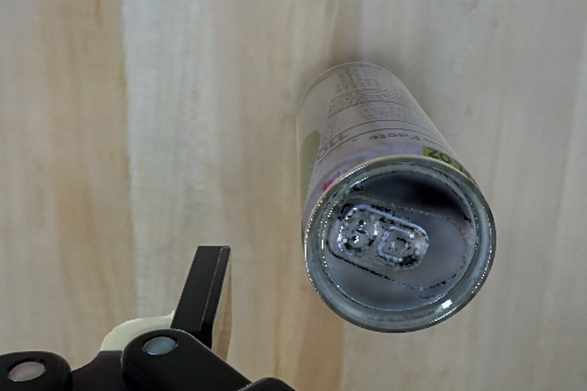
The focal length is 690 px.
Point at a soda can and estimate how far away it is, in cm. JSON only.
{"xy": [373, 243], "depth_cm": 18.3}
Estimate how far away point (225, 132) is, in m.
0.31
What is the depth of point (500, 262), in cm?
33.9
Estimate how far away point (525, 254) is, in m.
0.34
